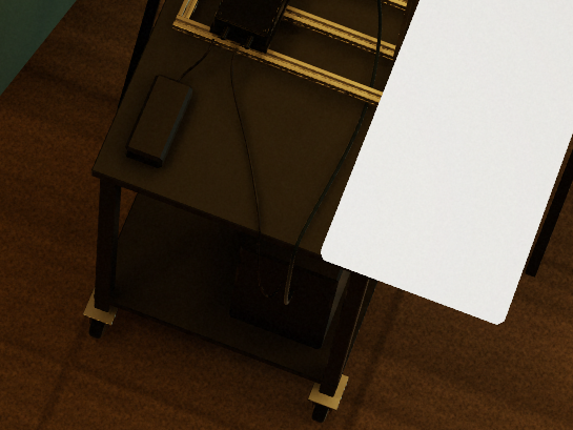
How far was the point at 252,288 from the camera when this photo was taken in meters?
4.858

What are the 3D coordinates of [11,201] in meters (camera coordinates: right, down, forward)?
(-0.496, -0.025, 5.229)

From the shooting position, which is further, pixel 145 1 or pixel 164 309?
pixel 145 1

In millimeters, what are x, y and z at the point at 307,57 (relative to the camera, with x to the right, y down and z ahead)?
(33, -249, 4588)

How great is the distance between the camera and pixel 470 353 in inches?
204.23

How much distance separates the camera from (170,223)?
5.077m

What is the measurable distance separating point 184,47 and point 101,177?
0.254 metres

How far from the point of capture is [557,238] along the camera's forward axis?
5.285 metres

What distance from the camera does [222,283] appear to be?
5043mm

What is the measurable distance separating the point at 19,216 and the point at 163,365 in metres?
0.382

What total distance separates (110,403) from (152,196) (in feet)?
2.350

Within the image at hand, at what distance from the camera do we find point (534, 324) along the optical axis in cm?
521.8

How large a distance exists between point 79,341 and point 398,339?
570 millimetres

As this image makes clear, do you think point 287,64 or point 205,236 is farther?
point 205,236

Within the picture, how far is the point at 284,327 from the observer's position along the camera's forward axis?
16.297ft

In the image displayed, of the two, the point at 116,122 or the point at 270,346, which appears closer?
the point at 116,122

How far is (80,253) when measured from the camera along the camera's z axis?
5201 mm
